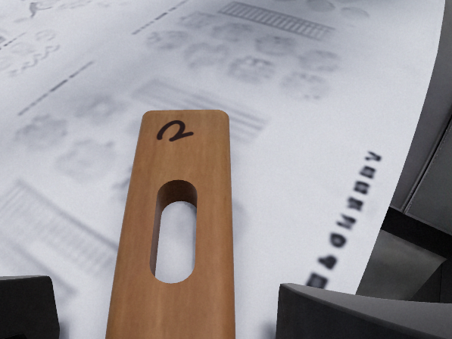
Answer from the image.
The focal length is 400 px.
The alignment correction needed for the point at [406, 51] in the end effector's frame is 10.0 cm right and 6.7 cm up.
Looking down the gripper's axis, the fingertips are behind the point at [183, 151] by 4.3 cm.
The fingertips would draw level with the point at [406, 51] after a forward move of 10.4 cm.
